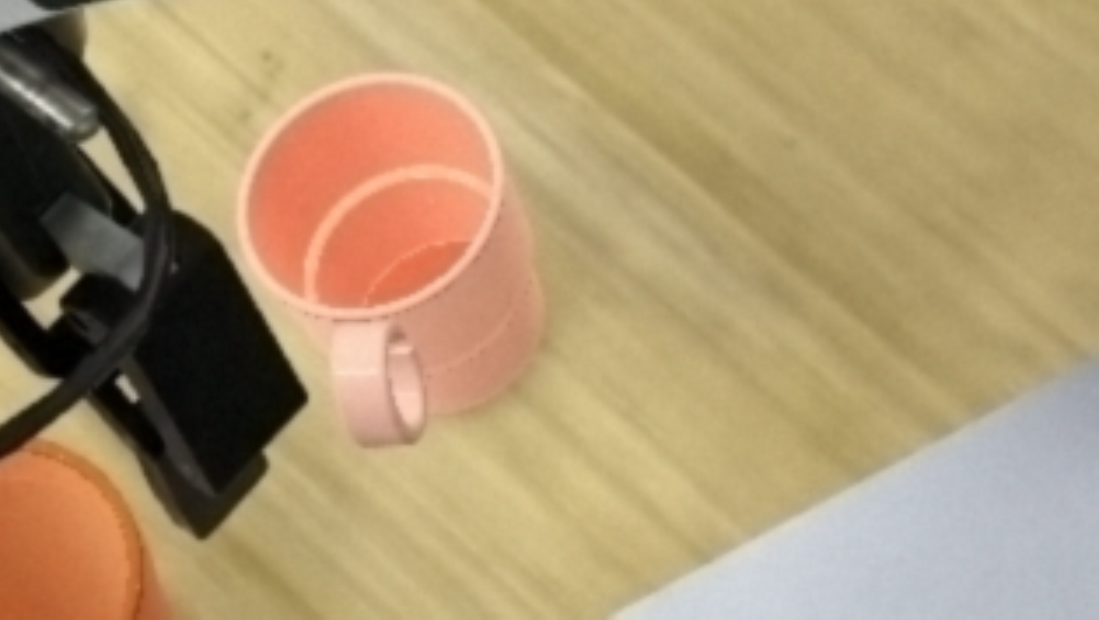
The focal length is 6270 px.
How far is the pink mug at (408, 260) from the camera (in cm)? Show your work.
True size ≈ 8.3 cm
Edges: (312, 95), (489, 399)
Size in pixels = √((489 − 312)² + (399 − 95)²) = 352 px
Depth = focal length × true size ÷ size in pixels = 6270 × 8.3 ÷ 352 = 147.8 cm
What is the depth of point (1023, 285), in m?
1.413
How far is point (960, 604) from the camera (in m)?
1.198
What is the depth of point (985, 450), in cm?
121.3
